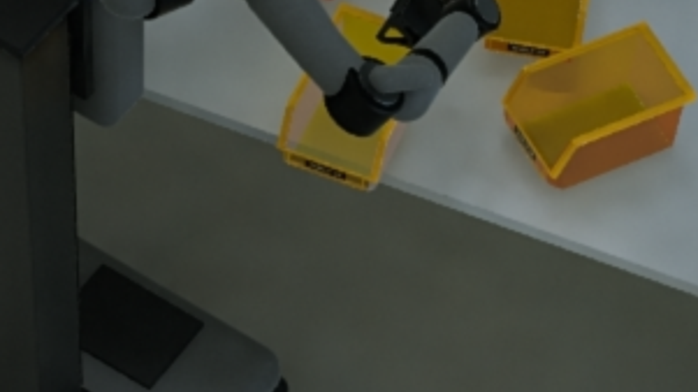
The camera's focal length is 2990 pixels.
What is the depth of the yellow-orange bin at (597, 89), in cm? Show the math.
True size ≈ 25.1 cm
Opposite edges: (517, 138), (681, 72)
Apparent size = √((681 − 517)² + (138 − 72)²) = 177 px
Depth = focal length × true size ÷ apparent size = 2990 × 25.1 ÷ 177 = 424.0 cm
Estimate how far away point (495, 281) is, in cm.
507.2
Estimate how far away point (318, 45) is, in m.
3.774
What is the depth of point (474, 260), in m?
5.093
